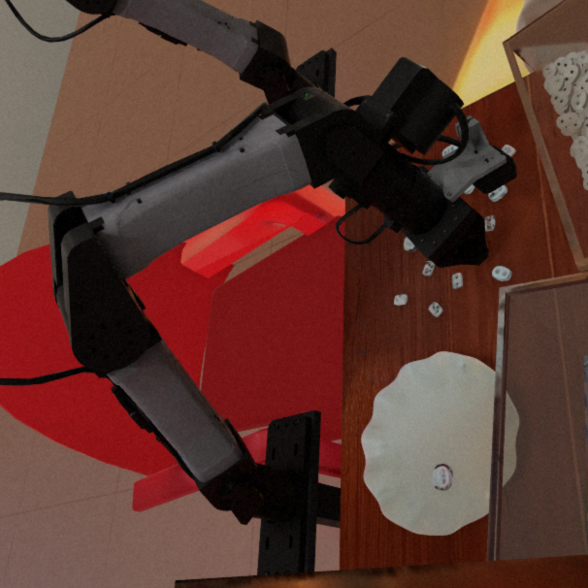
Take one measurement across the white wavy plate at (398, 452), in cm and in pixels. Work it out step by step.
Physical size: about 18.7 cm
Edge pixels: (422, 534), (430, 357)
Apparent size = sqrt((430 - 422)^2 + (534 - 357)^2) = 177 px
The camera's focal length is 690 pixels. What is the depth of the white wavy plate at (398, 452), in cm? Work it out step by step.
Distance from the camera = focal length * physical size / apparent size = 690 * 18.7 / 177 = 72.9 cm
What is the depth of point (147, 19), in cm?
93.0
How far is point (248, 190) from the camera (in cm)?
57.9
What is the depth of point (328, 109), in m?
0.576
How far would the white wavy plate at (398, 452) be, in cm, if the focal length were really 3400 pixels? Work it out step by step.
Distance from the camera = focal length * physical size / apparent size = 3400 * 18.7 / 177 = 359.2 cm
